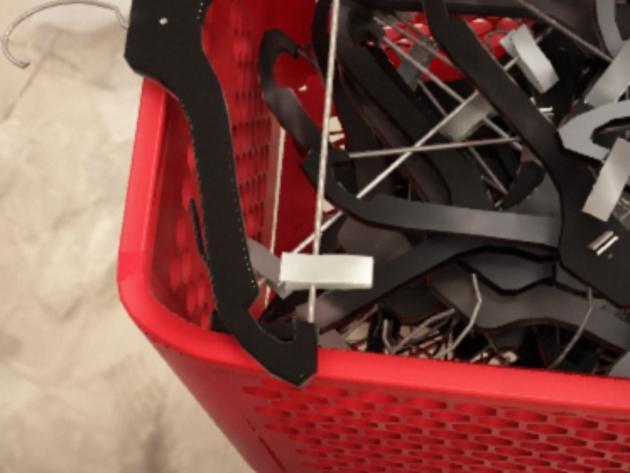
[request] From where the camera stands, is pixel column 139, row 433 or pixel column 551, row 5 closer?
[reply] pixel column 551, row 5
[request] From where the camera stands, is pixel column 48, row 450 or the black hanger seen at column 394, row 282 closer?
[reply] the black hanger seen at column 394, row 282
[request] From where the camera stands, is the red shopping cart seen at column 522, row 438 or pixel column 325, row 213 closer?
[reply] the red shopping cart seen at column 522, row 438
[request] From where the camera stands, is pixel column 418, row 382 or pixel column 201, row 441 closer?
[reply] pixel column 418, row 382
[request] For the log: distance between the red shopping cart seen at column 522, row 438 and the black hanger seen at column 394, row 282?
[reply] 0.127 meters
[request] Give me the depth of pixel column 198, row 134.
[reply] 0.636 meters
[request] Next, the distance between pixel column 48, row 450 and pixel column 201, row 441.
[reply] 0.207 meters
